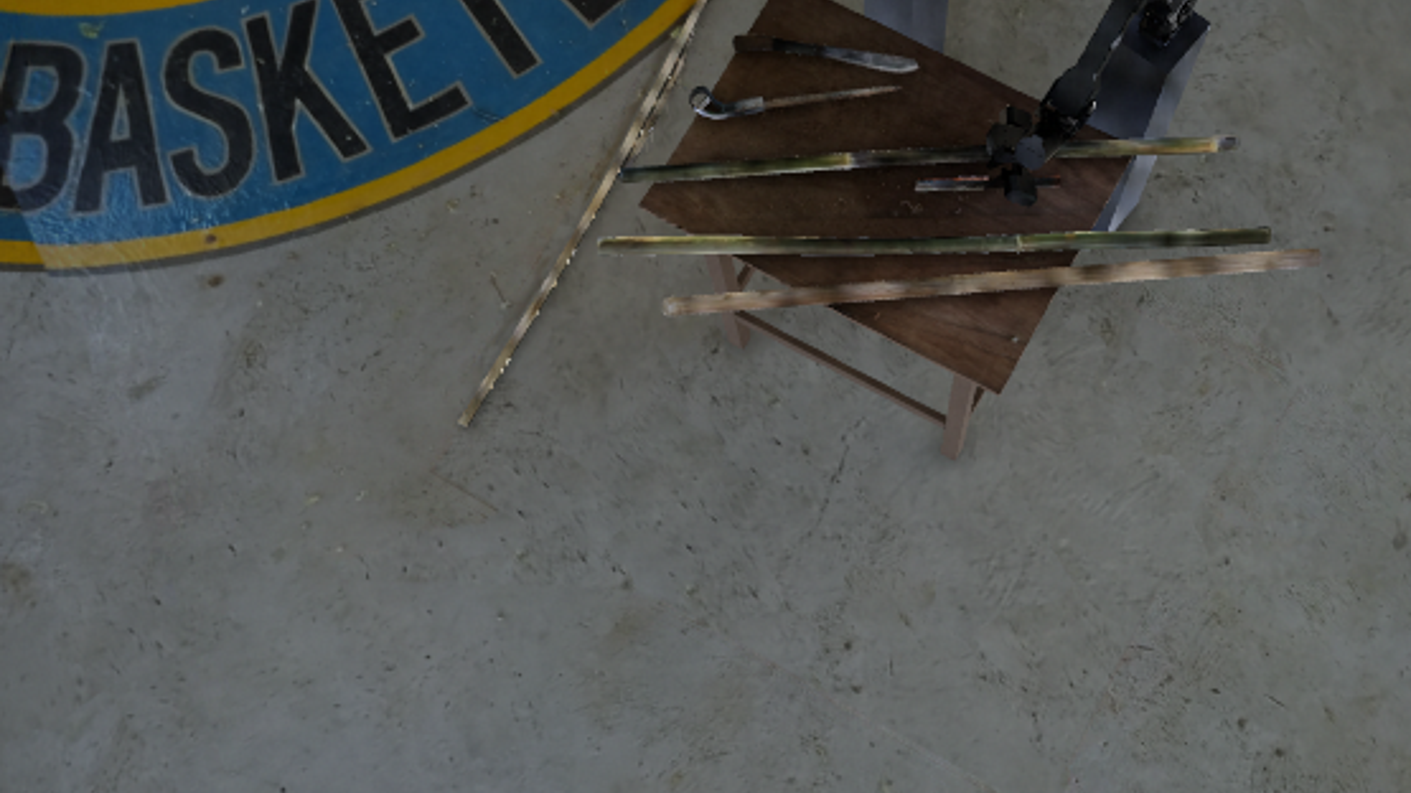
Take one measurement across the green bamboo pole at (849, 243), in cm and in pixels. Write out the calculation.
Actual span ≈ 123.7 cm
Edge pixels: (597, 248), (1270, 237)
Span in pixels = √((1270 − 597)² + (248 − 237)²) = 673 px
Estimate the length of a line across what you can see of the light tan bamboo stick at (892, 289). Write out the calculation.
Actual span ≈ 119.7 cm
Edge pixels: (661, 307), (1321, 256)
Span in pixels = √((1321 − 661)² + (307 − 256)²) = 662 px
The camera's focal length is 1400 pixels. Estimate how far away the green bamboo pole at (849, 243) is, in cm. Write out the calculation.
Depth = focal length × actual span / span in pixels = 1400 × 123.7 / 673 = 257.3 cm
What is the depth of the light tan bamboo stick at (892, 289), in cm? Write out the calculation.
Depth = focal length × actual span / span in pixels = 1400 × 119.7 / 662 = 253.1 cm
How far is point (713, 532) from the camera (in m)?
3.304
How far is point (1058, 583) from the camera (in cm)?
323.9
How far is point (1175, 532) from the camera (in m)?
3.254
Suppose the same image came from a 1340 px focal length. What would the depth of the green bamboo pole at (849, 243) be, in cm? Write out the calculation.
Depth = focal length × actual span / span in pixels = 1340 × 123.7 / 673 = 246.3 cm
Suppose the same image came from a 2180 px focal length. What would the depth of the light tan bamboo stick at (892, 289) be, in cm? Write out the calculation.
Depth = focal length × actual span / span in pixels = 2180 × 119.7 / 662 = 394.2 cm
